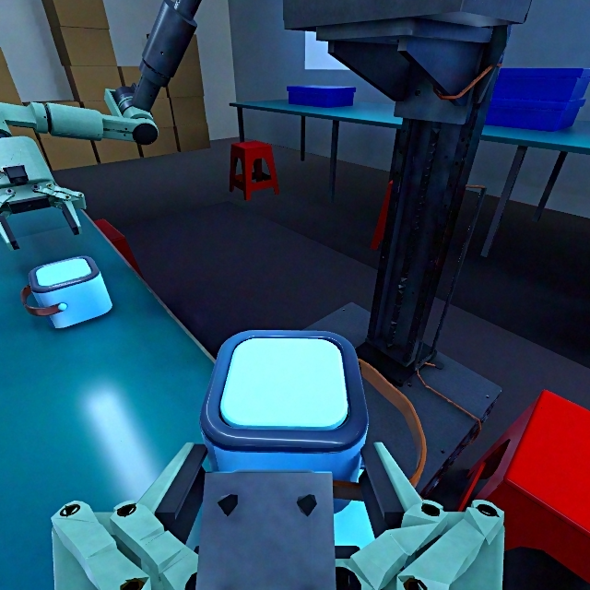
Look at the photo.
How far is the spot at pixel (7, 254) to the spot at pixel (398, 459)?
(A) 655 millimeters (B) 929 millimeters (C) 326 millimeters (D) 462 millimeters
B
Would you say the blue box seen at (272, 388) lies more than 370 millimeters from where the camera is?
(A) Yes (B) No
B
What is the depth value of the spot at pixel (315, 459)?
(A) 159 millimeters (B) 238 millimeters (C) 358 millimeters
A
